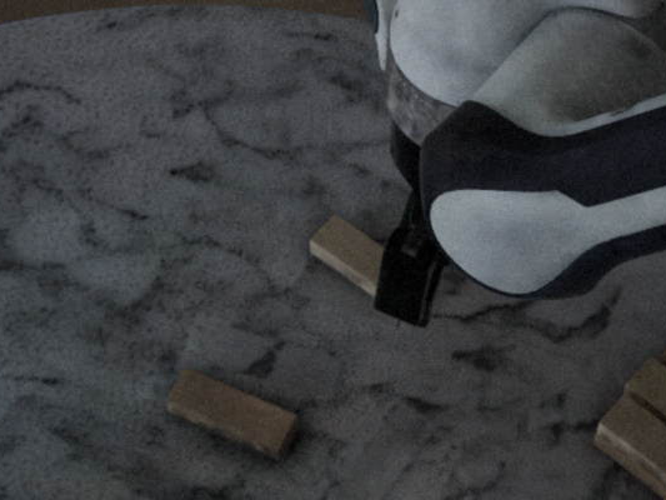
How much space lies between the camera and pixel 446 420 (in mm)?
1294

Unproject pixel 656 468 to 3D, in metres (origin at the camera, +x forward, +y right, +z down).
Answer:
(1.244, 0.184, 0.124)

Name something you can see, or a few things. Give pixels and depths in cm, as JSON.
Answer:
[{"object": "wooden block", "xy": [349, 249], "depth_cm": 133.5}]

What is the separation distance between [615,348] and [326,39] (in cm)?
28.8

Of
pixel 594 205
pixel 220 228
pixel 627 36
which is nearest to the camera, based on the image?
pixel 594 205

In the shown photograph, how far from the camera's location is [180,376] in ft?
4.24

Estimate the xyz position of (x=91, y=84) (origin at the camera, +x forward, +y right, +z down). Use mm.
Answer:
(1419, -157, -108)

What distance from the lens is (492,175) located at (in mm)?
931

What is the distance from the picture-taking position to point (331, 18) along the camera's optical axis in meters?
1.44

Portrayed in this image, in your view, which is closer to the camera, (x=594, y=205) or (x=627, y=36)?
(x=594, y=205)

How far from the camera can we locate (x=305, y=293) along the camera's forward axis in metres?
1.34

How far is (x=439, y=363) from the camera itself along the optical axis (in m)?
1.31

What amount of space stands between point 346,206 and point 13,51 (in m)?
0.25

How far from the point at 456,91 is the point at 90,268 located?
14.64 inches

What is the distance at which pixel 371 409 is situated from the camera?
4.261 ft

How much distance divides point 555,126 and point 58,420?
47.9 centimetres

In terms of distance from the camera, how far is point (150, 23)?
4.735 ft

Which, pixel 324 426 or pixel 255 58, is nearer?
pixel 324 426
